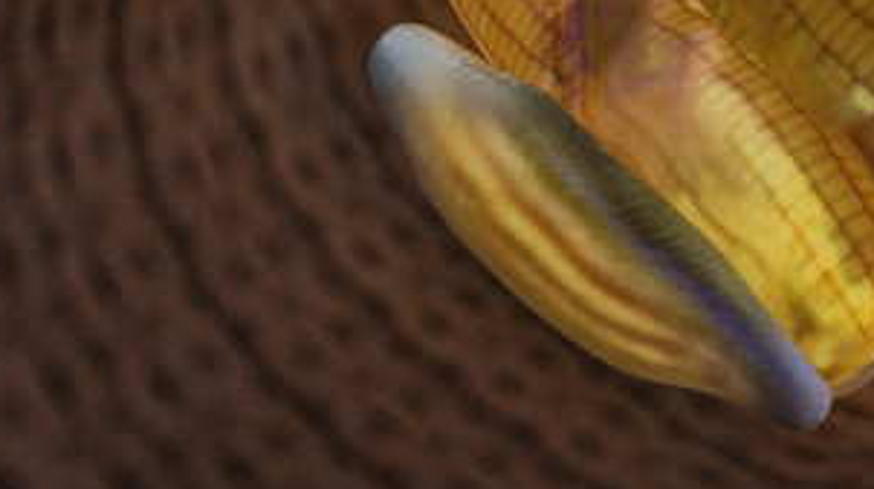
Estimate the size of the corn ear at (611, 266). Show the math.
Actual size: about 14.2 cm
Edges: (373, 47), (790, 430)
Size in the image = sqrt((790 - 373)^2 + (430 - 47)^2) = 566 px
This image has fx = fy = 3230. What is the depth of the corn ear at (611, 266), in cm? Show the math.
Depth = focal length * actual size / size in the image = 3230 * 14.2 / 566 = 81.0 cm
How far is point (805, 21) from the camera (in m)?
0.768
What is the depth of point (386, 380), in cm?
75.1
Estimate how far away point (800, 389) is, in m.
0.751
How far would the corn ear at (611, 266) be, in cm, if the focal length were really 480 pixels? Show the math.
Depth = focal length * actual size / size in the image = 480 * 14.2 / 566 = 12.0 cm
